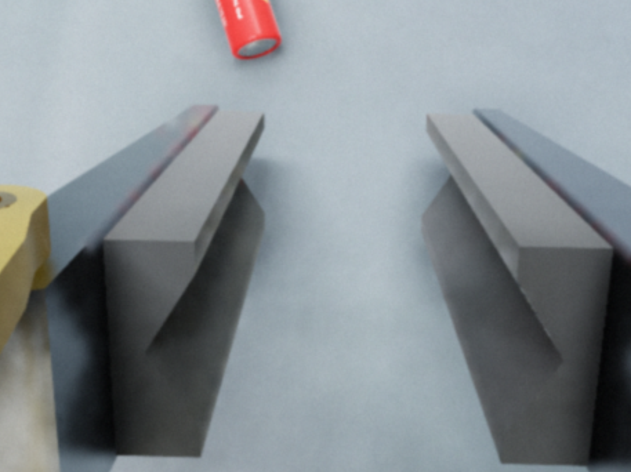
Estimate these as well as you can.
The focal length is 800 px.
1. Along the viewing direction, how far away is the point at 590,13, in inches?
~6.4 in
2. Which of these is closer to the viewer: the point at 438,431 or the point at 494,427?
the point at 494,427
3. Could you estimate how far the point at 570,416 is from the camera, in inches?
~2.7 in
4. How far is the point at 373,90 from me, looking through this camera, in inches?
~6.3 in
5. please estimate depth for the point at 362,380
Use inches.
~6.0 in
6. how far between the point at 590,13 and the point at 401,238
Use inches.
~2.4 in
